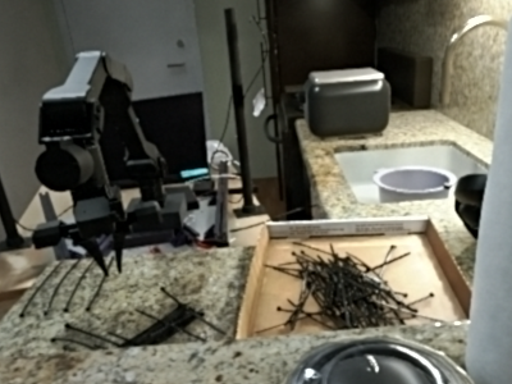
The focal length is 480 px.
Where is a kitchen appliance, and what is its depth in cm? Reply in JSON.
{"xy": [347, 103], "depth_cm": 162.1}
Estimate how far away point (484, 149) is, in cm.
147.5
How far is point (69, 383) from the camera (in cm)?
44.3
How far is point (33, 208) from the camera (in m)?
1.52
